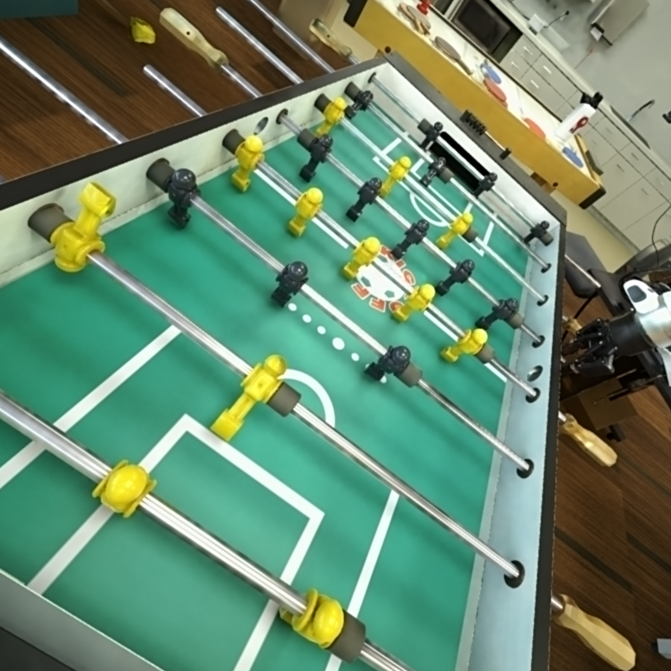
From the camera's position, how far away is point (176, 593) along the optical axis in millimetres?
411

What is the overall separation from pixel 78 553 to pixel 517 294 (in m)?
0.96

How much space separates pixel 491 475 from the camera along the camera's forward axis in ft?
2.12

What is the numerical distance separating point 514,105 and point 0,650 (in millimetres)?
2491

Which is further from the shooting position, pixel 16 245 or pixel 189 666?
pixel 16 245

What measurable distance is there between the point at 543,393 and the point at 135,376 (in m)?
0.62

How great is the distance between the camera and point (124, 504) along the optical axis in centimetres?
34.7

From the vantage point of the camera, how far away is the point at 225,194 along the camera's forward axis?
669mm

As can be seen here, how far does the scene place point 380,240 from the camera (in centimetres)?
80.9

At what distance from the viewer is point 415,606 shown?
501 mm

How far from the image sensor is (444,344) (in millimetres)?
749

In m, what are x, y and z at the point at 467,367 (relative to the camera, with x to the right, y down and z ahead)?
(0.264, 0.058, 0.750)

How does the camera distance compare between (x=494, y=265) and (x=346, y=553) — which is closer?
(x=346, y=553)

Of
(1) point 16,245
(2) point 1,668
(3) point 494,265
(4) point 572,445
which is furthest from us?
(4) point 572,445

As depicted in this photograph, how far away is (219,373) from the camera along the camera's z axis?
52.6 cm

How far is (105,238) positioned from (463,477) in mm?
619

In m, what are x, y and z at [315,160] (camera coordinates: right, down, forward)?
(-0.033, -0.337, 0.728)

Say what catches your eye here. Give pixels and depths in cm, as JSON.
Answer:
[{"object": "foosball rod", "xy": [503, 308], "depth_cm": 74.8}]
